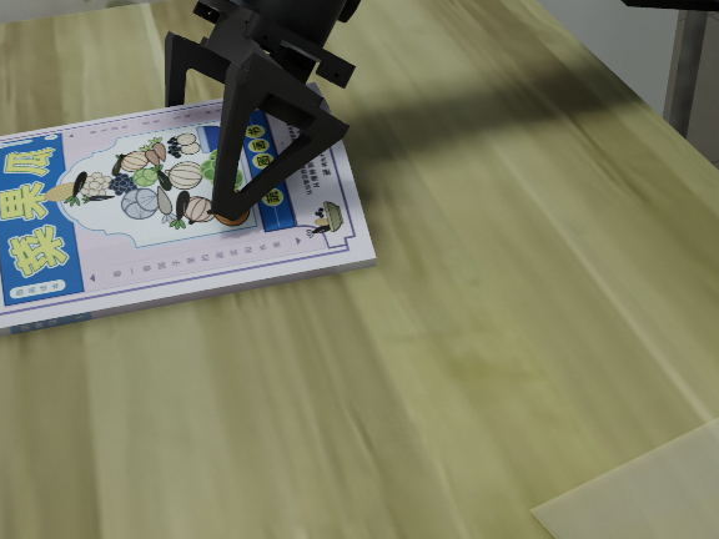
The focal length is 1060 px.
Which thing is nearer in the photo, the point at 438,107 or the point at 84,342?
the point at 84,342

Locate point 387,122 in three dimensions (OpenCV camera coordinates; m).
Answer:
(0.018, -0.097, 0.698)

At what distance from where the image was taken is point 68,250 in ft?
1.808

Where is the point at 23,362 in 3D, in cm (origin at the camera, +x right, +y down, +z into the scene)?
(-16.5, 4.6, 51.6)

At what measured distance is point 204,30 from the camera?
82.8cm

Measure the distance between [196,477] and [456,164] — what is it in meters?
0.284

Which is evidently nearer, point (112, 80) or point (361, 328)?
point (361, 328)

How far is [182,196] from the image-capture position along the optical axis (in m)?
0.572

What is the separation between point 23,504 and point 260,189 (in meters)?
0.200

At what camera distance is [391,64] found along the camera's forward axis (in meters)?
0.769

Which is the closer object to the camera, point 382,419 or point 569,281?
point 382,419

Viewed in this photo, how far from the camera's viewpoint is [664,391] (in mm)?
487

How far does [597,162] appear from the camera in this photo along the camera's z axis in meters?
0.649

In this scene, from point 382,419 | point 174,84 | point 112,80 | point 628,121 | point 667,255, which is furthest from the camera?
point 112,80

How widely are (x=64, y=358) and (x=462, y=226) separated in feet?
0.752

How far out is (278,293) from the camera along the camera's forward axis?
554 millimetres

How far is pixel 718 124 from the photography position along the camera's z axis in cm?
217.5

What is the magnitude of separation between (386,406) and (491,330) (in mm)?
74

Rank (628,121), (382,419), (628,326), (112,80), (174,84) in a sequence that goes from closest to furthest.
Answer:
(382,419), (628,326), (174,84), (628,121), (112,80)

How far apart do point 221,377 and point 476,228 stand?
17.7 cm

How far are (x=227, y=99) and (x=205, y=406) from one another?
0.502 ft

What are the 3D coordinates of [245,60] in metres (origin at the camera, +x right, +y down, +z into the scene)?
(-0.055, -0.102, 0.513)

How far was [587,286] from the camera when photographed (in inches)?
21.70
